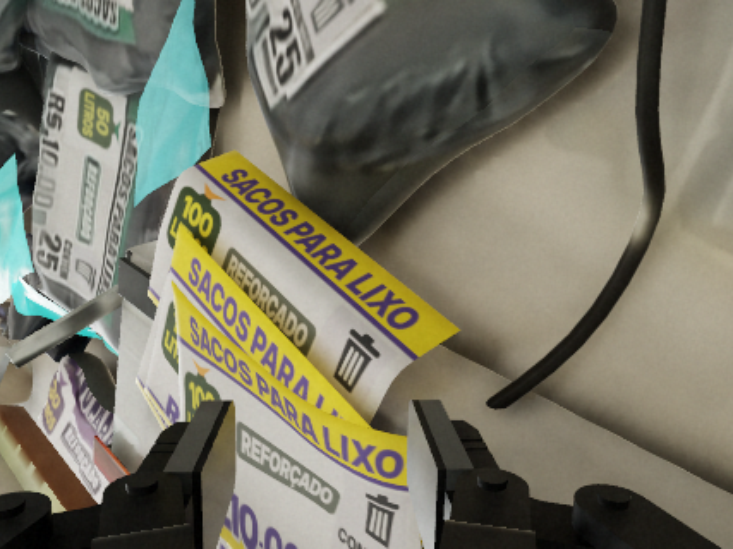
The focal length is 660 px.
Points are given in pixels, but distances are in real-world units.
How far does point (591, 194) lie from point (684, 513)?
0.10 meters

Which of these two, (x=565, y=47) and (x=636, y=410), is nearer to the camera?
(x=565, y=47)

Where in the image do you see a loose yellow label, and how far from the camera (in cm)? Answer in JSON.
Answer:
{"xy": [272, 354], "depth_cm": 23.9}

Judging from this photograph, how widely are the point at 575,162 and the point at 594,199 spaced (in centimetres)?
1.5

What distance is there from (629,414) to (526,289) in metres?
0.06

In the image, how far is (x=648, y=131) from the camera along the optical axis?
0.18 meters

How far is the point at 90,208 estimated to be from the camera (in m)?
0.42

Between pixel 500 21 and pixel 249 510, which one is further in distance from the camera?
pixel 249 510

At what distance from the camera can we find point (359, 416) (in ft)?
0.68

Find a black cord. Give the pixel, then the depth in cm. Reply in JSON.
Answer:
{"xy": [610, 294], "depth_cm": 21.1}

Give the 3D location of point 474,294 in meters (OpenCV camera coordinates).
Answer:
(0.043, 0.008, 0.260)

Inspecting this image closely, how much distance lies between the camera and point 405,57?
21.5cm

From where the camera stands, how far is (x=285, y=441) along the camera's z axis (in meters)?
0.24

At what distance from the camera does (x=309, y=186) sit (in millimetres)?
268

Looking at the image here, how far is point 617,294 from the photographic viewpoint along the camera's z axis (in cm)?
21.0

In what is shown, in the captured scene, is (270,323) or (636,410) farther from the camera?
(270,323)

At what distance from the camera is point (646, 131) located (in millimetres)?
179

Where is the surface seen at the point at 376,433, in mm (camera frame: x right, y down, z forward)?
(3, 48, 202)

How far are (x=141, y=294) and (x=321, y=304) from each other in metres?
0.14
